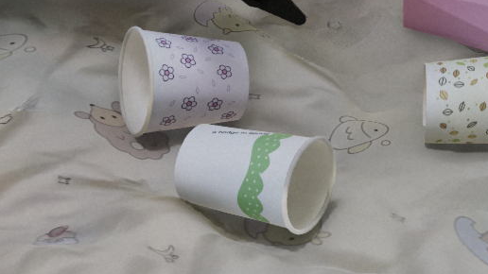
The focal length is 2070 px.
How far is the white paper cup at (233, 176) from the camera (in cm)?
130.2
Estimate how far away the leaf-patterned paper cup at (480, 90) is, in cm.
137.2
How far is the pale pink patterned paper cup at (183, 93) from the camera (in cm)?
135.8
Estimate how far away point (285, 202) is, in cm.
123.8
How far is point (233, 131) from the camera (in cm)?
127.7
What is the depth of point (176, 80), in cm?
135.1
